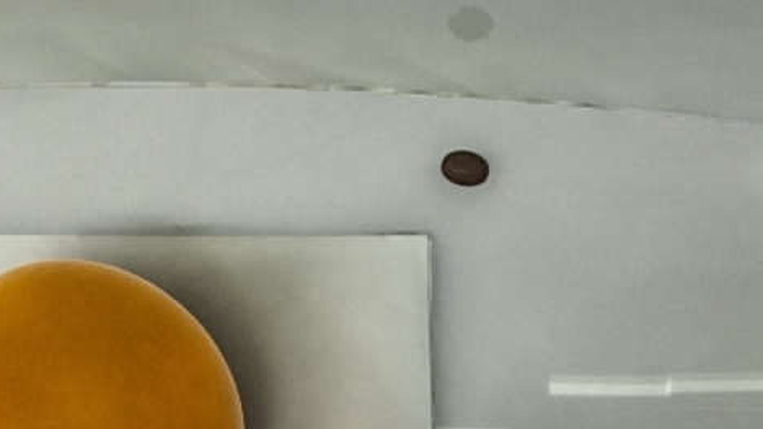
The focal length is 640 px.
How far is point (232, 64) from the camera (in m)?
0.127
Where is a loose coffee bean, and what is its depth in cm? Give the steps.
Position in the image: (458, 162)
Opposite edges: (440, 168), (488, 168)
Size in pixels = 488 − 440 = 48 px
Physical size ≈ 1.0 cm
Distance = focal length × physical size / size in pixels = 640 × 1.0 / 48 = 13.3 cm
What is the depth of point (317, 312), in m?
0.135
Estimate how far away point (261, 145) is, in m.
0.140
